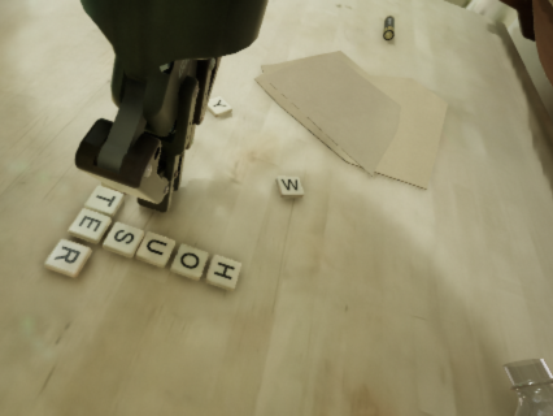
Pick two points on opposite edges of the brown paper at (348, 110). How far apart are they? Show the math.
Real span ≈ 19.7 cm
Edges: (258, 76), (438, 145)
Span in pixels = sqrt((438 - 258)^2 + (145 - 76)^2) = 193 px
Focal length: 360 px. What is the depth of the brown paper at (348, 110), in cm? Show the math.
Depth = focal length * real span / span in pixels = 360 * 19.7 / 193 = 36.7 cm
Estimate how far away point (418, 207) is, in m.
0.31
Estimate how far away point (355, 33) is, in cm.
48.0
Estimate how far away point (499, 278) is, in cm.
27.9
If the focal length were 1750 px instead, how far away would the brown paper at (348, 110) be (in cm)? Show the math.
Depth = focal length * real span / span in pixels = 1750 * 19.7 / 193 = 178.6 cm
